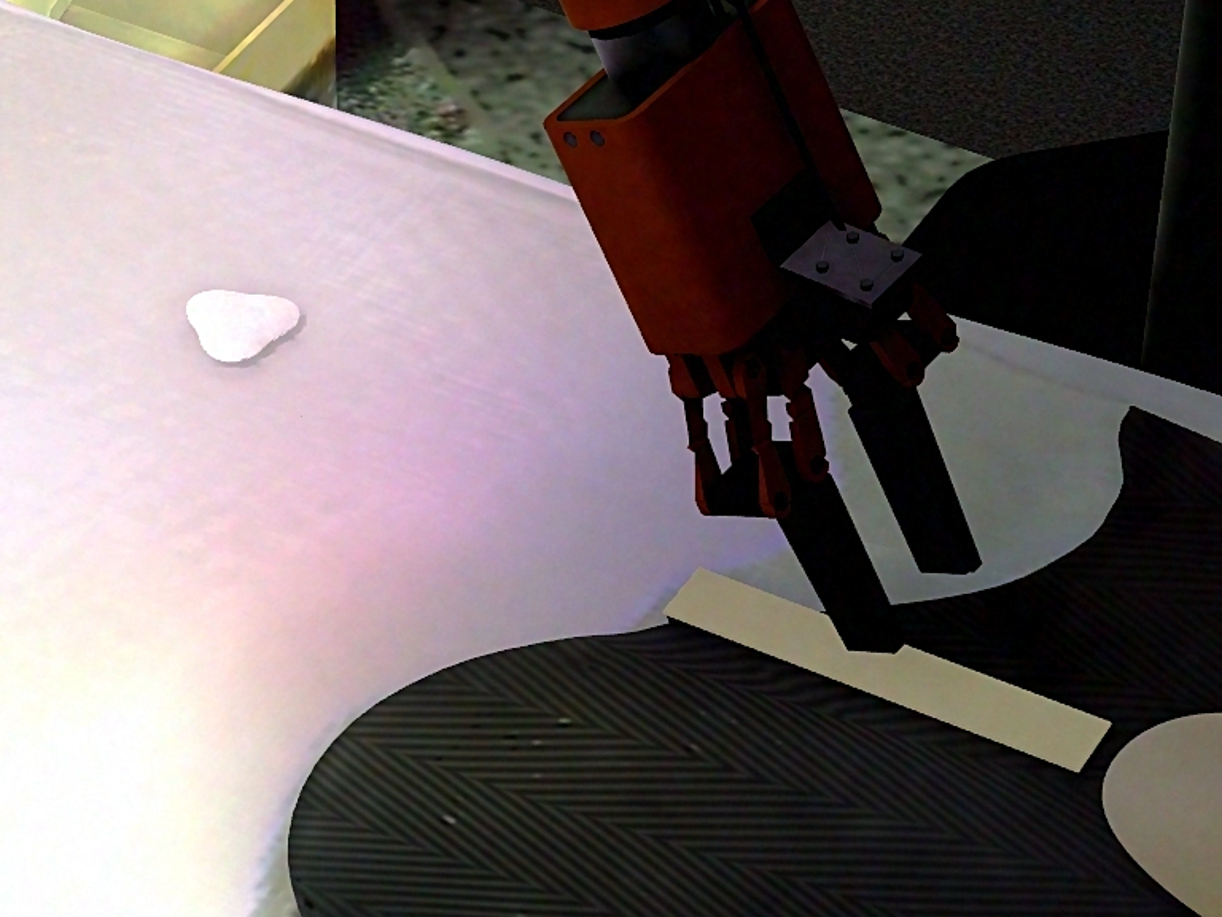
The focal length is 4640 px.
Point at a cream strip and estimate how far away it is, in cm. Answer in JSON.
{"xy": [731, 620], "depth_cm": 149.1}
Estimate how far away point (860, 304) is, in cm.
137.1
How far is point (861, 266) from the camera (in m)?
1.378
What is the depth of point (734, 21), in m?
1.378
